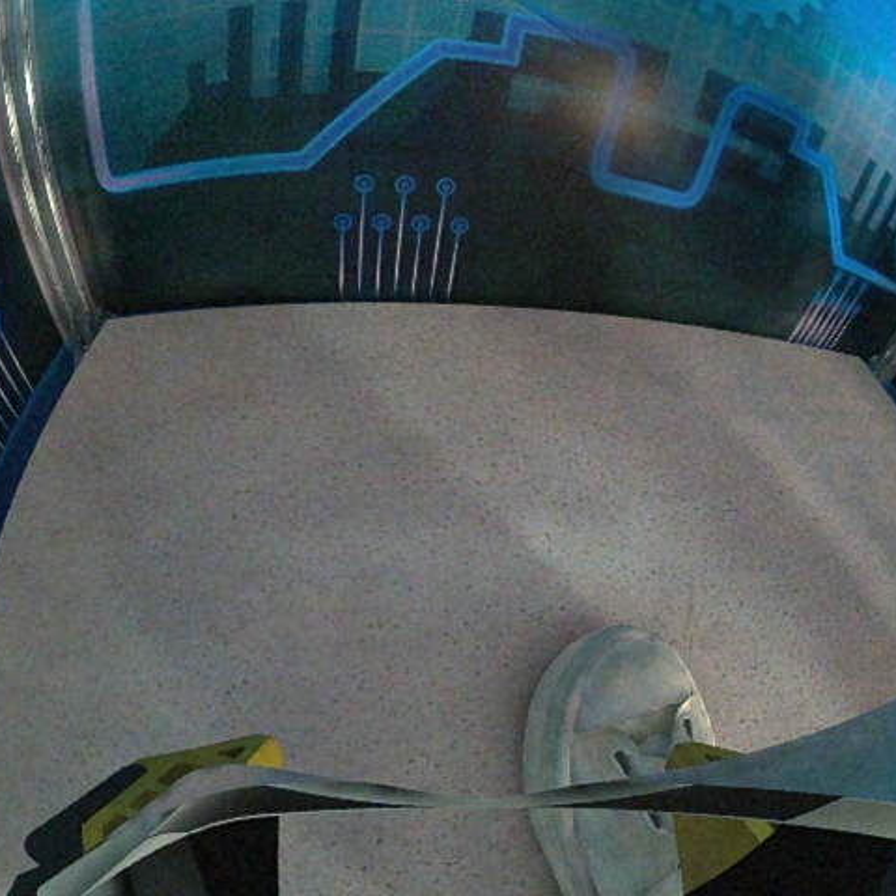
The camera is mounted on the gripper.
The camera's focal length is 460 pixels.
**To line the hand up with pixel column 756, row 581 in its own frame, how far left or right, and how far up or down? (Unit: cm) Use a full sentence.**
To center pixel column 756, row 581 on the tool axis, the gripper moves 21.4 cm to the right and 8.4 cm down.

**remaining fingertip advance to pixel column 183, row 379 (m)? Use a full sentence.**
The along-axis distance from the fingertips to pixel column 183, row 379 works out to 0.275 m.

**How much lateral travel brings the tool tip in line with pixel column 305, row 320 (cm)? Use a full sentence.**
Measured sideways from the fingers, the position of pixel column 305, row 320 is 16.9 cm to the left.

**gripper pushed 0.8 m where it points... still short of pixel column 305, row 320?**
No

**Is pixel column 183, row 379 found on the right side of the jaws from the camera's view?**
No

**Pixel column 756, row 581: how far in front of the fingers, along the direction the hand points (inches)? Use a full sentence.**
Along where the gripper points, the separation between its tips and pixel column 756, row 581 is 7.5 in.

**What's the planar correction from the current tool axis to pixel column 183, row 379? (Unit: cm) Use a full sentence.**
To line the gripper up with pixel column 183, row 379 in its own frame, it should move 25.7 cm to the left and 5.9 cm up.

